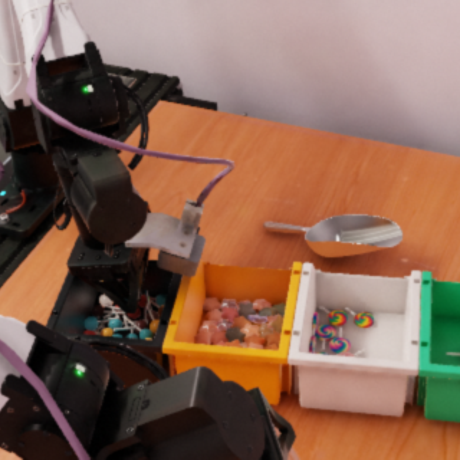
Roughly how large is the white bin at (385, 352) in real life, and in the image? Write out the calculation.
Actual size ≈ 12.1 cm
Opposite edges: (292, 335), (419, 344)
Size in the image = √((419 - 292)² + (344 - 335)²) = 127 px
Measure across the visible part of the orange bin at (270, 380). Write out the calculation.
Actual size ≈ 12.0 cm
Opposite edges: (169, 321), (291, 333)
Size in the image = √((291 - 169)² + (333 - 321)²) = 123 px
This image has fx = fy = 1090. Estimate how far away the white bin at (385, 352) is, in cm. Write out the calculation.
Depth = focal length × actual size / size in the image = 1090 × 12.1 / 127 = 103.9 cm
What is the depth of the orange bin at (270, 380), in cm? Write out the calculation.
Depth = focal length × actual size / size in the image = 1090 × 12.0 / 123 = 106.3 cm
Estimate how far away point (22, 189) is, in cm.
135.4
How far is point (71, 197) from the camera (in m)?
1.065
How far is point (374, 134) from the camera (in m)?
1.515
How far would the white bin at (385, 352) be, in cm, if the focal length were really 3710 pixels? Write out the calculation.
Depth = focal length × actual size / size in the image = 3710 × 12.1 / 127 = 353.5 cm
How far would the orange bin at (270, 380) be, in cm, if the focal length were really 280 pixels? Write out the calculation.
Depth = focal length × actual size / size in the image = 280 × 12.0 / 123 = 27.3 cm
